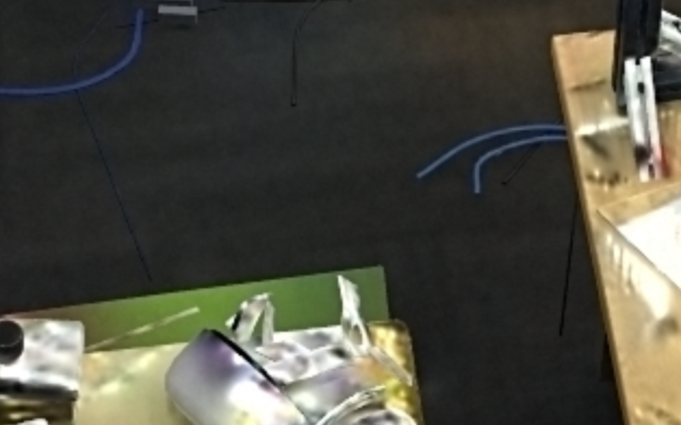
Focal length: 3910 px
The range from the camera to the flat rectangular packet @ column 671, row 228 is 4.49 m.
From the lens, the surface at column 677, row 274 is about 4.45 m away.
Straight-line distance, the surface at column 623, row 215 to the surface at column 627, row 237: 0.03 m.
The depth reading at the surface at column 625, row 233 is 4.48 m.
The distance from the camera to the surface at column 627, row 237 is 4.48 m.
